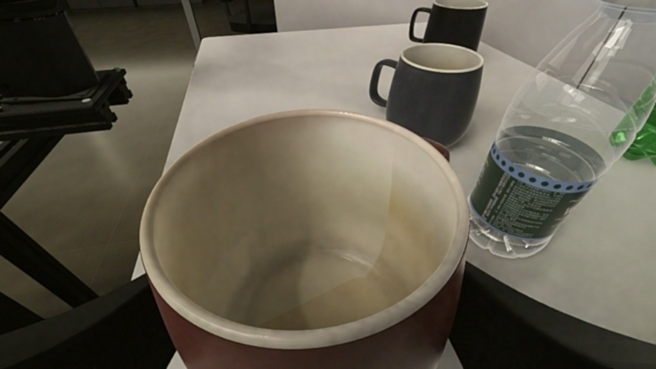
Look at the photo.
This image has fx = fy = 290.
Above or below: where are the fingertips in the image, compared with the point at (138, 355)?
Above.
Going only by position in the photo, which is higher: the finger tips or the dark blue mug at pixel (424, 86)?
The dark blue mug at pixel (424, 86).
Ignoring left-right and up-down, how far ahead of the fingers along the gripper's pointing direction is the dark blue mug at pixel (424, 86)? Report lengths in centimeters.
18.0 centimeters.
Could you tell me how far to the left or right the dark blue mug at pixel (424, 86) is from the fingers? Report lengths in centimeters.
9.3 centimeters to the right.
